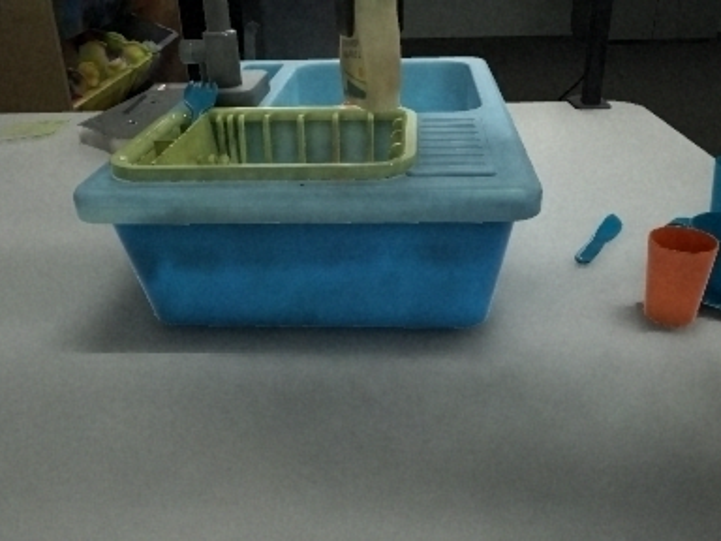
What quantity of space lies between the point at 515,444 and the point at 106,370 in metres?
0.238

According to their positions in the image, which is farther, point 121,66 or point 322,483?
point 121,66

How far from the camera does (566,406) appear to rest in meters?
0.377

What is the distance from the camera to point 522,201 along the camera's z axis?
0.383m

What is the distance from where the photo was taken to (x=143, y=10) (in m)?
2.054

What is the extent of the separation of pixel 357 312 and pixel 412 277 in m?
0.044

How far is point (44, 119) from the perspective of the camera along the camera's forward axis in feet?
3.069

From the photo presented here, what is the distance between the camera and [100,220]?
0.404m

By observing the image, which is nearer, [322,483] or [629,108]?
[322,483]

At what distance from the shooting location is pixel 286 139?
533 mm

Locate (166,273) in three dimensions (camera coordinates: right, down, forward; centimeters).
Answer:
(-11.8, 0.2, 43.7)

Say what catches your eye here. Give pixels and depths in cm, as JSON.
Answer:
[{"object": "blue toy sink", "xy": [475, 156], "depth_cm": 42.8}, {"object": "orange cup", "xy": [680, 290], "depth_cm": 42.8}, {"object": "yellow green drainer basket", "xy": [173, 158], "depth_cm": 44.6}, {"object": "blue fork", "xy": [198, 106], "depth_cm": 52.3}, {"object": "cream bottle", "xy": [378, 34], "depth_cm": 41.4}]

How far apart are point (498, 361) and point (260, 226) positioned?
160mm

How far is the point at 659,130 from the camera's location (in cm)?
82.4

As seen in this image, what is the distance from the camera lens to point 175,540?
0.307 metres

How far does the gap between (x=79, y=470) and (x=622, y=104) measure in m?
0.823

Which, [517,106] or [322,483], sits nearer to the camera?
[322,483]

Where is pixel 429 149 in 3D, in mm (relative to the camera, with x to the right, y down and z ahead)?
(43, -76, 444)
